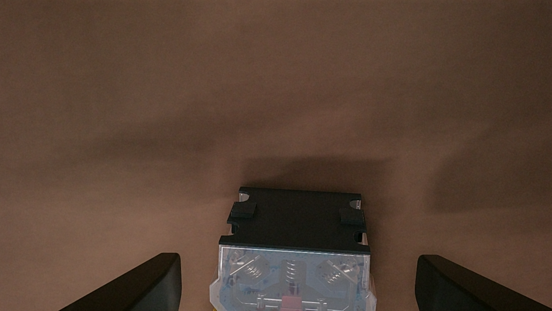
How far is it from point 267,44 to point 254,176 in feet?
0.116

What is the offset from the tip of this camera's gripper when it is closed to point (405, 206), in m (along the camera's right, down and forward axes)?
(0.030, -0.014, 0.020)

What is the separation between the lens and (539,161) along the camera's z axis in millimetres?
120

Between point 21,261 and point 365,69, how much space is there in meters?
0.119

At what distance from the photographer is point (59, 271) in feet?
0.490

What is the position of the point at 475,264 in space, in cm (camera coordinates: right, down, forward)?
(5.6, 3.0, 13.4)

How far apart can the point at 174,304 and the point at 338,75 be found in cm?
6.4

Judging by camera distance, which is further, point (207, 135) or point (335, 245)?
point (207, 135)

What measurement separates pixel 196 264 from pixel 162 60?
6.2 centimetres

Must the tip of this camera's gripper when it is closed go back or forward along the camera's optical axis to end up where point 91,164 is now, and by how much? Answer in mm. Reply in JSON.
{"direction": "forward", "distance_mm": 24}

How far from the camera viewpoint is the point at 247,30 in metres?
0.113

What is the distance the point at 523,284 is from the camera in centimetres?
13.5

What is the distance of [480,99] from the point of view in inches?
4.51

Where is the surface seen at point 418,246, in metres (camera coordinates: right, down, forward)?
(0.040, 0.025, 0.133)

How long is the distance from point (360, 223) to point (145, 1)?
0.237 feet

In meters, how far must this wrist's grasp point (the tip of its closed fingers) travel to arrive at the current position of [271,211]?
0.017

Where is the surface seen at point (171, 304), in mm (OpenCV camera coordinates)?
(-21, 30, 97)

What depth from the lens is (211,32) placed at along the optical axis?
0.114 metres

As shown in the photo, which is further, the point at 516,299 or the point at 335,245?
the point at 335,245

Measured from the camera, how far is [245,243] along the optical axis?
10.3cm

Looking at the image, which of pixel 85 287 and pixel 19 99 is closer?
pixel 19 99

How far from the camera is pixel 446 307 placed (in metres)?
0.090

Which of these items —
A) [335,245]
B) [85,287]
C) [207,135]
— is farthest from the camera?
[85,287]

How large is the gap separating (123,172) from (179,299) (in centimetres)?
4.4

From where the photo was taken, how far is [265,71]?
11.7 centimetres

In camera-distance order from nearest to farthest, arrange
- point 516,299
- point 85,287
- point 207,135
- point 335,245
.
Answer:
point 516,299 → point 335,245 → point 207,135 → point 85,287

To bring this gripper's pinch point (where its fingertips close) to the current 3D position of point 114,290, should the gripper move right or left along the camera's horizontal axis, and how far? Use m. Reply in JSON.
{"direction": "left", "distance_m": 0.033}
